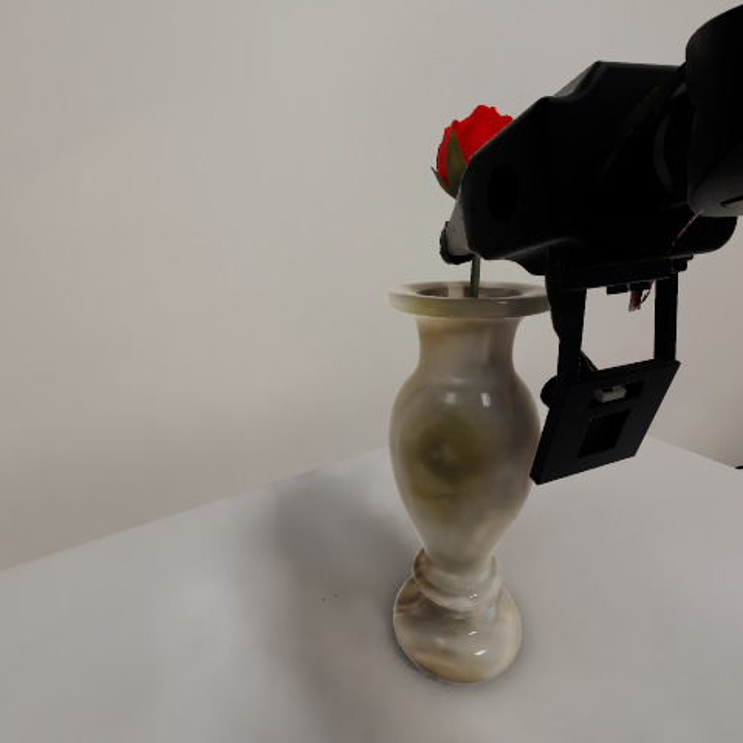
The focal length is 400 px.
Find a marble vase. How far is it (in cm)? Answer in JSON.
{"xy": [449, 400], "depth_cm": 16.7}
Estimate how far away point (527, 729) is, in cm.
18.9
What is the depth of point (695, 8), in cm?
86.0
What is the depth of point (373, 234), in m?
0.693
